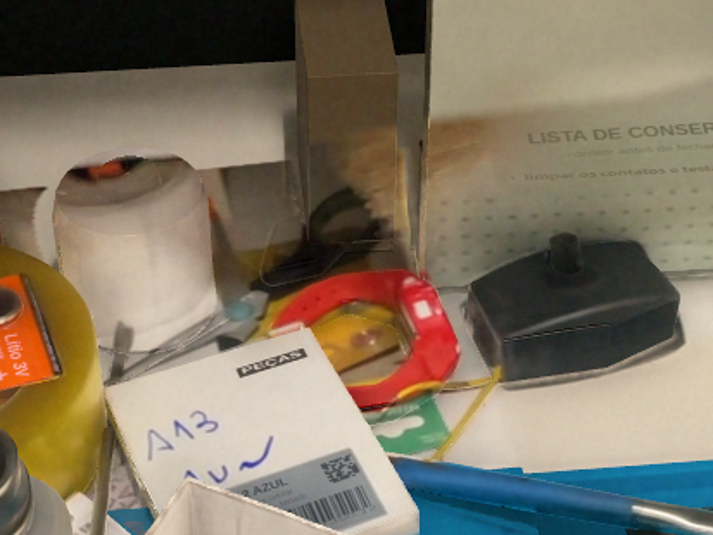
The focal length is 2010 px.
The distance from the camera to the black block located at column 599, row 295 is 29.5 inches.
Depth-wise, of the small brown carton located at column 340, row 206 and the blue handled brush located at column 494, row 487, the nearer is the blue handled brush.
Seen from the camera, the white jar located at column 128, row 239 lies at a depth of 28.5 inches.
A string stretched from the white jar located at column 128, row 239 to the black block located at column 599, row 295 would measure 6.9 inches.
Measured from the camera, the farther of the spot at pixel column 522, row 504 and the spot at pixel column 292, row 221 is the spot at pixel column 292, row 221.
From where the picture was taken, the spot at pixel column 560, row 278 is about 29.8 inches away.
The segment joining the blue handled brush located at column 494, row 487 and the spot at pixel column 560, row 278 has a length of 4.4 inches.
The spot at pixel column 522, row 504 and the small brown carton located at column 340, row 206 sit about 6.4 inches from each other.
